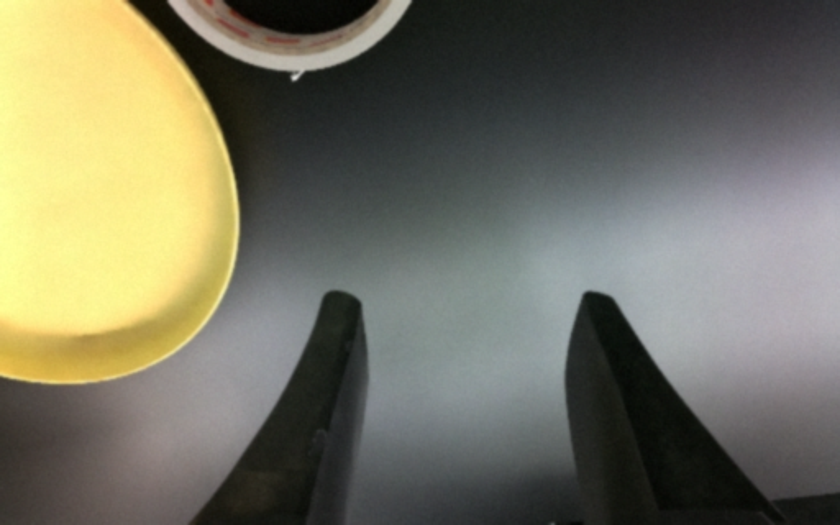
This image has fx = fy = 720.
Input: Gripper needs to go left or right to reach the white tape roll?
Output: Left.
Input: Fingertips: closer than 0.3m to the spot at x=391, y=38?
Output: Yes.
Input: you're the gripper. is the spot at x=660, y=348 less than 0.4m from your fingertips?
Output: Yes.
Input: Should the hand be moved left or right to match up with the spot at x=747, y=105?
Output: Right.
